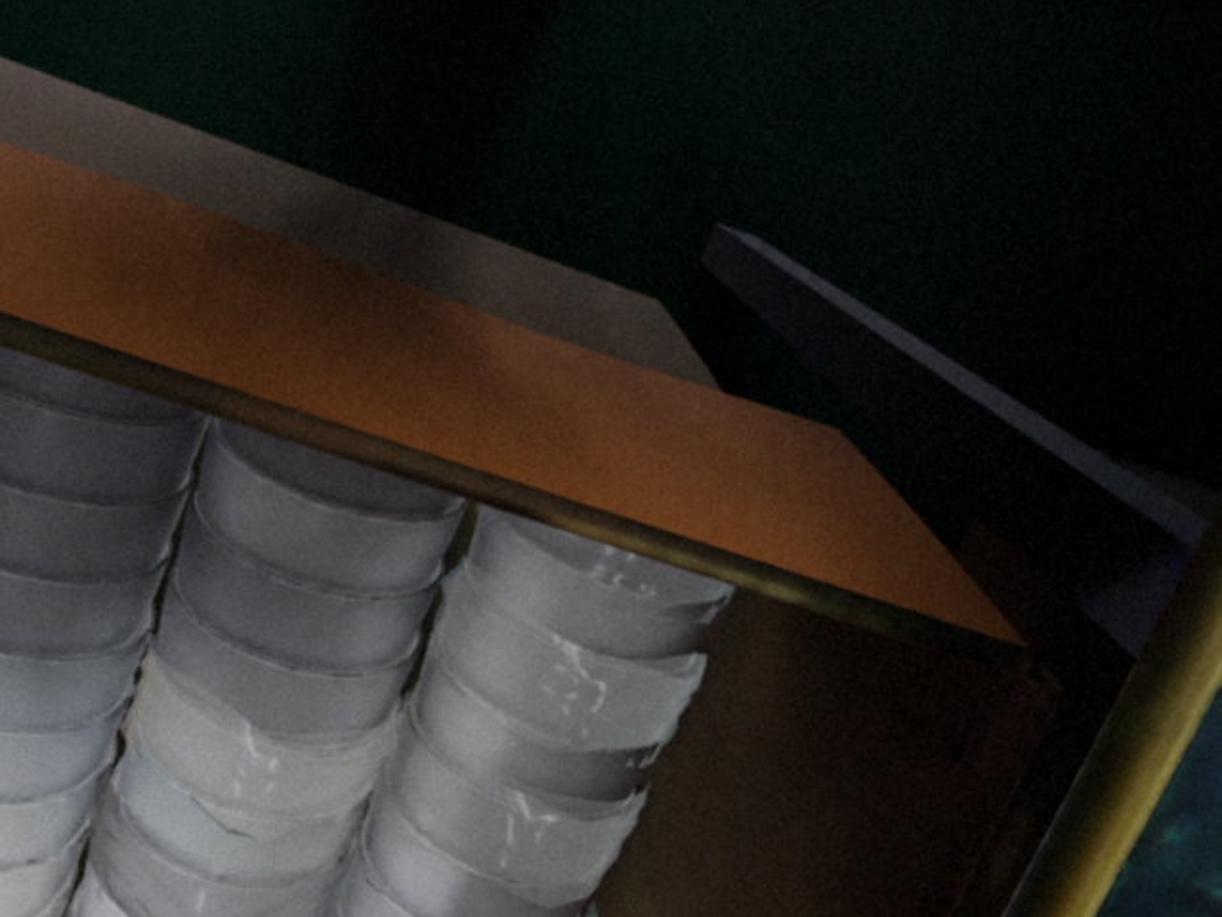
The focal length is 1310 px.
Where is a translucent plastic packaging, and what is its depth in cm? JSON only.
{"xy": [316, 784], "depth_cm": 55.8}
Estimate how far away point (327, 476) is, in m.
0.52
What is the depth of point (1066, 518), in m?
0.36
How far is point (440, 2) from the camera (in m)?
0.90
